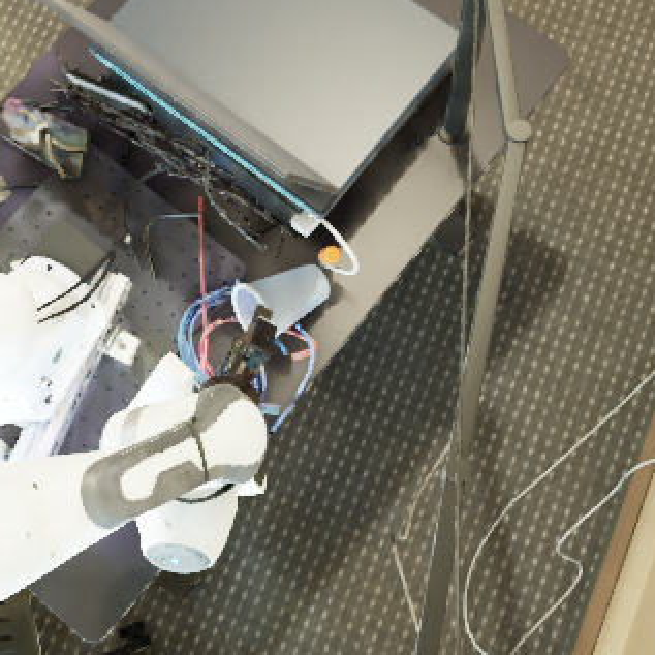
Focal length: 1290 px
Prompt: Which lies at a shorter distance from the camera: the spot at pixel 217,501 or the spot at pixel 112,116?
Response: spot at pixel 217,501

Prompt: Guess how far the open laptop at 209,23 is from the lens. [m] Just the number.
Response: 1.67

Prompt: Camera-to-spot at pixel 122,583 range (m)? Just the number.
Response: 1.64

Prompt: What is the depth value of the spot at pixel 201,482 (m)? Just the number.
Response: 1.24

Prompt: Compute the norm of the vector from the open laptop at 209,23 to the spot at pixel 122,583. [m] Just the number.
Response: 0.73

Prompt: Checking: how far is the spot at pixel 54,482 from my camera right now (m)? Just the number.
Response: 1.13

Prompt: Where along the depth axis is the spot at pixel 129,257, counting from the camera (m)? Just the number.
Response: 1.73

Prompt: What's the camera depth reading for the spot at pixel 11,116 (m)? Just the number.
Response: 1.78

